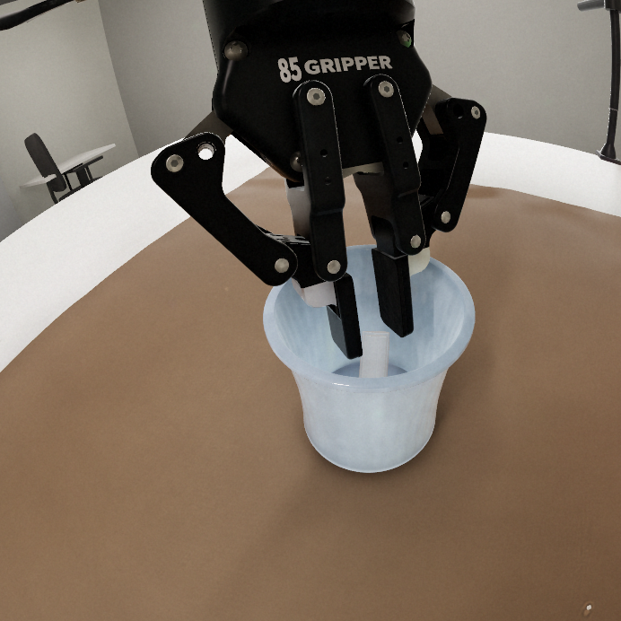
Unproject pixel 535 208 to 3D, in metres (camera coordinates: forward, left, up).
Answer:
(0.384, -0.320, 0.142)

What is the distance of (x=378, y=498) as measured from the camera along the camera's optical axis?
161 millimetres

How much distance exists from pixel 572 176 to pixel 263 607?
77.0 centimetres

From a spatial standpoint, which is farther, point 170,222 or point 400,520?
point 170,222

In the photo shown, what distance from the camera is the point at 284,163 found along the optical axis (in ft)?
0.328

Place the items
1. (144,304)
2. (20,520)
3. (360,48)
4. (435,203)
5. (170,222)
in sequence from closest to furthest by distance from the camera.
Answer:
(360,48)
(435,203)
(20,520)
(144,304)
(170,222)

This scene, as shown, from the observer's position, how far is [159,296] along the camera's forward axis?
13.11 inches

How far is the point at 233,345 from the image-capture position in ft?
0.870

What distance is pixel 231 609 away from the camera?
0.119 m

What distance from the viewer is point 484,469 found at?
0.527 ft

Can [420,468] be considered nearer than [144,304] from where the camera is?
Yes

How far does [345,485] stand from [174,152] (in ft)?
0.584

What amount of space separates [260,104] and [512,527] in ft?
0.734

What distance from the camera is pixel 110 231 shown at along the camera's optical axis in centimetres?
52.1

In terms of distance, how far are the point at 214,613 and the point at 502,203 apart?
1.727 feet

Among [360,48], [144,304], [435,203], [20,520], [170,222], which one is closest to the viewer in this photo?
[360,48]

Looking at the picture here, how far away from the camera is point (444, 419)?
19.1cm

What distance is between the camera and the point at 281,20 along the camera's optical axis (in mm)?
68

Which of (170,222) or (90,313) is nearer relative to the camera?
(90,313)

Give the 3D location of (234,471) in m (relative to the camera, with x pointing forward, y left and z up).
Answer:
(0.183, 0.045, -0.098)

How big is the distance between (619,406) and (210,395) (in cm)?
30.4

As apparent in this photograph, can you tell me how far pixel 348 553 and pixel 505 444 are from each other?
111 mm

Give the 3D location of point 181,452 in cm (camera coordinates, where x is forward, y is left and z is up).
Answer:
(19.5, 8.4, -9.4)
